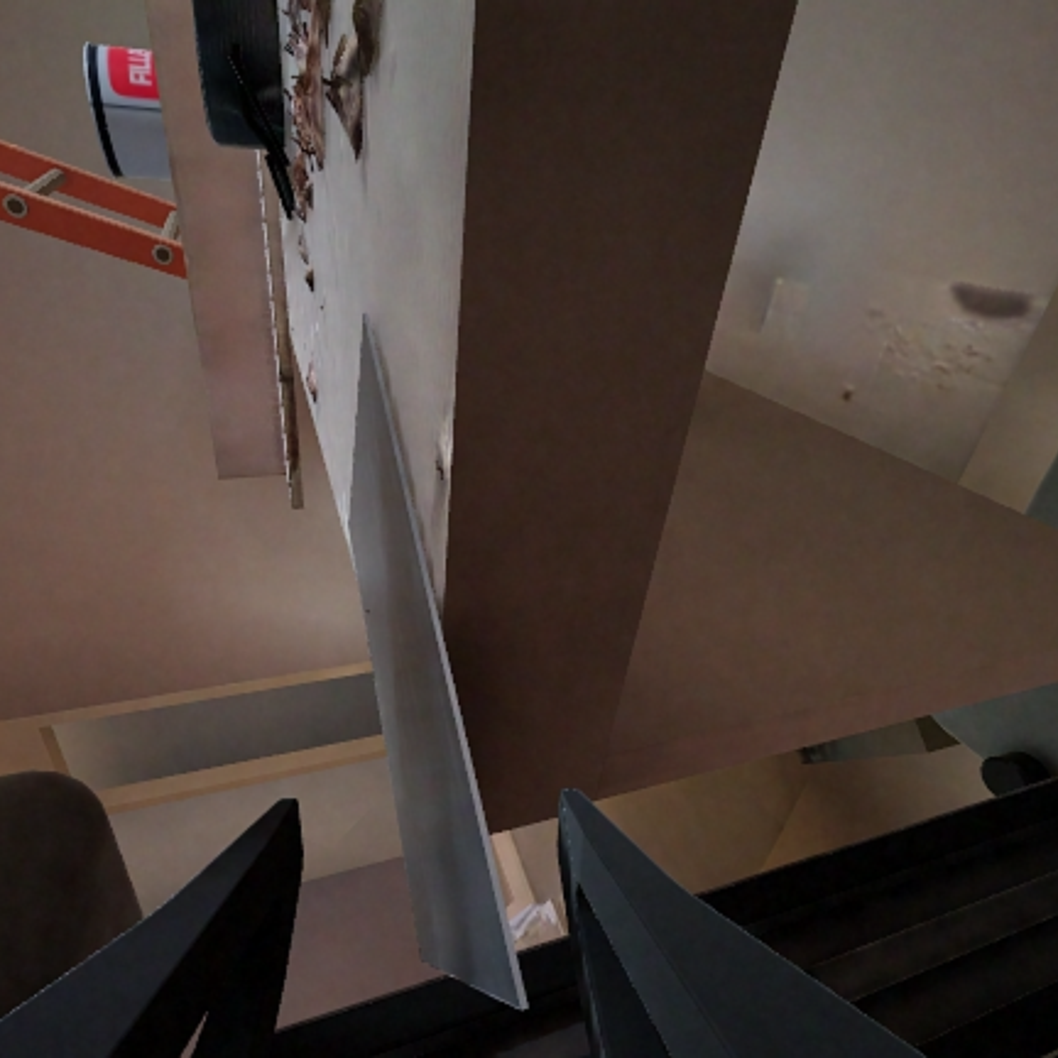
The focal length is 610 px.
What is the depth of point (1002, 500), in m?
0.708
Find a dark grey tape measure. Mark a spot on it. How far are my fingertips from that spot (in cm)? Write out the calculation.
Where the fingertips would meet: at (430, 824), depth ≈ 10.7 cm
Dark grey tape measure: at (241, 94), depth ≈ 30.3 cm
Ahead = object depth - fingertip depth = 30.3 - 10.7 = 19.6 cm
Right of the fingertips ≈ -10.7 cm
Down from the fingertips ≈ -26.7 cm
Straight-line distance = √(ahead² + right² + down²) = √(19.6² + (-10.7)² + (-26.7)²) = 34.8 cm
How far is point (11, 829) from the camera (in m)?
0.152
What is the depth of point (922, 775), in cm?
83.4
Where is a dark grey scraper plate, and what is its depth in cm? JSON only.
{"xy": [420, 755], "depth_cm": 12.6}
